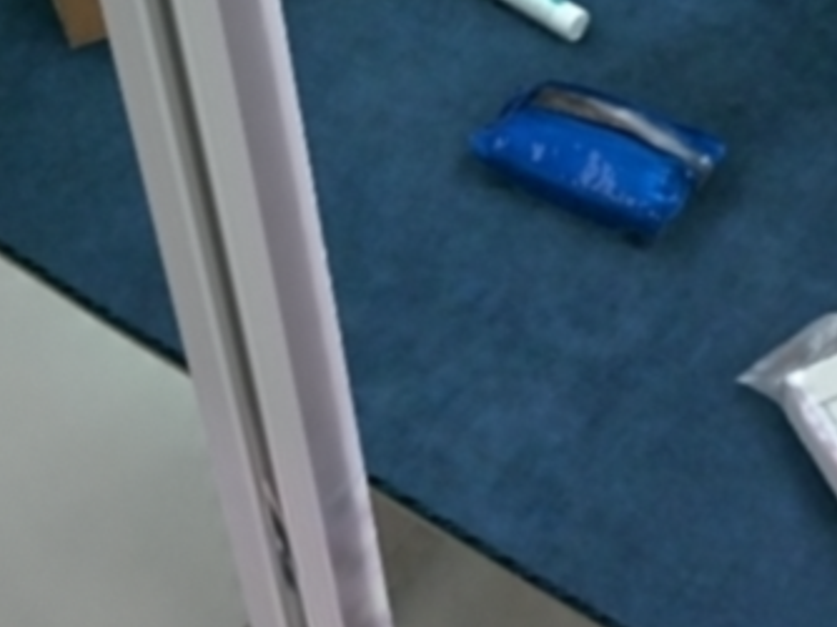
Width-wise, the blue packet at x=642, y=184 comes in at 6 centimetres.
Looking through the camera, the blue packet at x=642, y=184 is about 146 centimetres away.
At its longest, the blue packet at x=642, y=184 measures roughly 10 centimetres.
